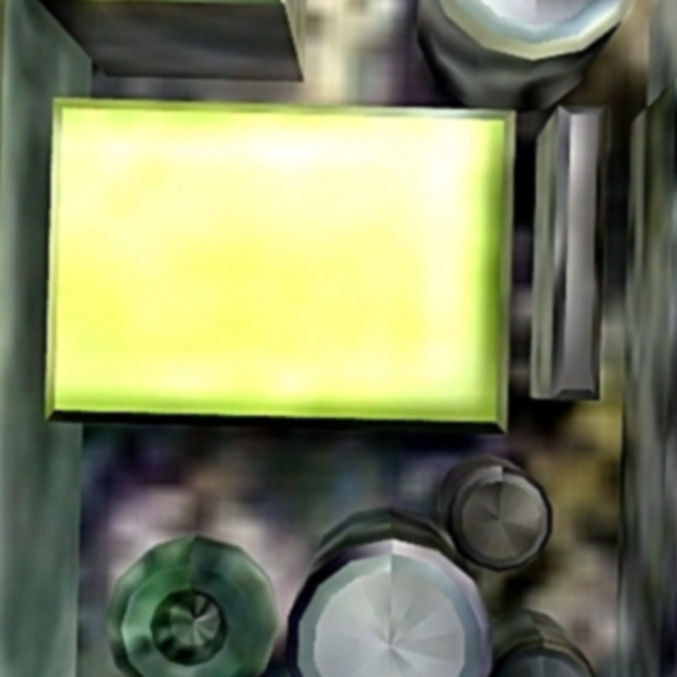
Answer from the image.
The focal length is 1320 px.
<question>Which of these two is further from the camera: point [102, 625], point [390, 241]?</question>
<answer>point [102, 625]</answer>
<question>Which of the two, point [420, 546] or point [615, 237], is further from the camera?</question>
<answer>point [615, 237]</answer>
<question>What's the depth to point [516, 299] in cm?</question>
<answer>11</answer>
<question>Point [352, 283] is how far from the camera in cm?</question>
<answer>8</answer>
